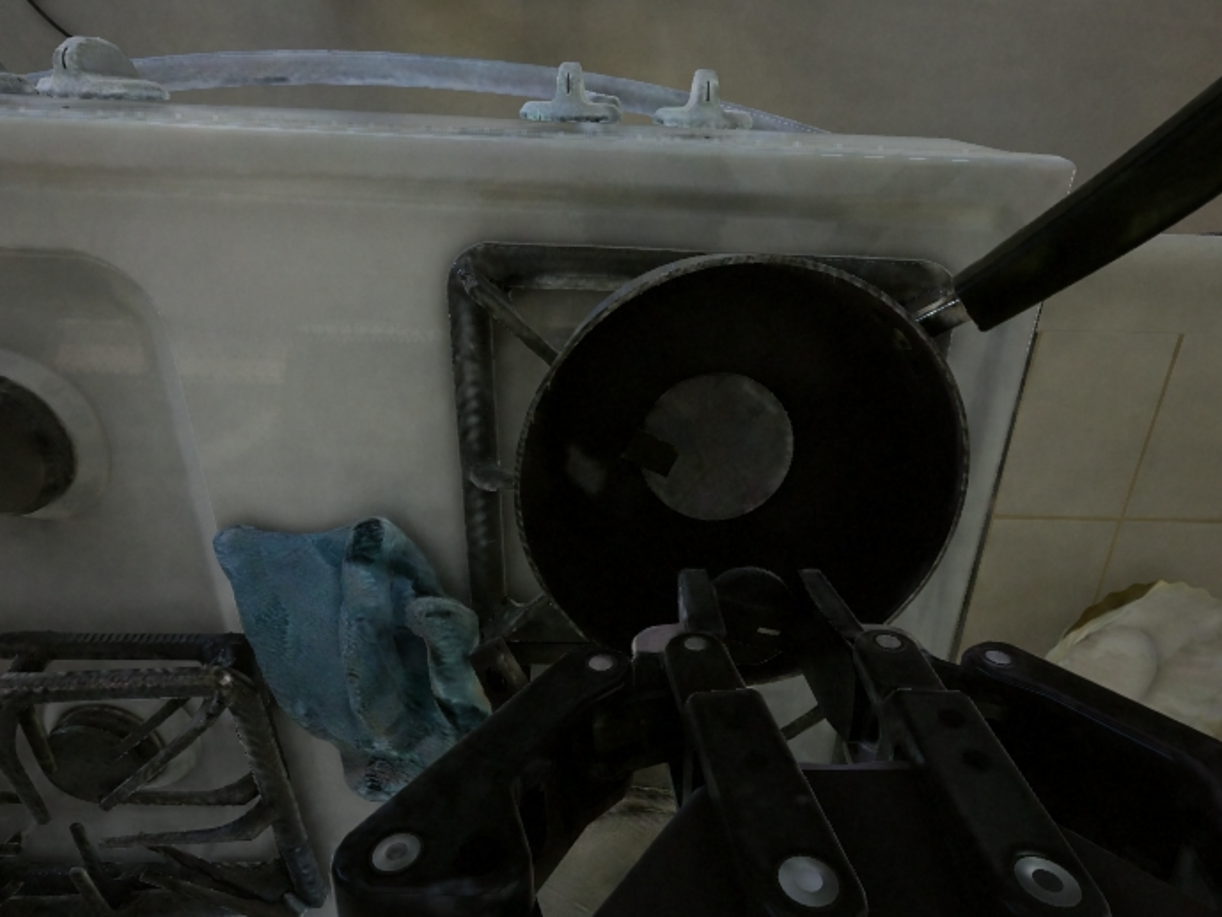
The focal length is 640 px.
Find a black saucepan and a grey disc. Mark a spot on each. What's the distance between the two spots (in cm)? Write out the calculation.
Black saucepan: pixel (813, 323), depth ≈ 31.3 cm
Grey disc: pixel (713, 460), depth ≈ 33.5 cm
Offset in the image plane ≈ 7.9 cm
Depth offset = 33.5 - 31.3 = 2.2 cm
Total distance = √(offset in the image plane² + depth offset²) = √(7.9² + 2.2²) = 8.2 cm
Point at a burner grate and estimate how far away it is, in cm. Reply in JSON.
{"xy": [194, 901], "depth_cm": 47.6}
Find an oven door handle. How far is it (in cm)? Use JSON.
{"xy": [259, 62], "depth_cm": 41.8}
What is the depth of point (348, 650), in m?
0.346
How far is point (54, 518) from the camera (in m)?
0.406
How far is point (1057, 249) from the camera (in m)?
0.213
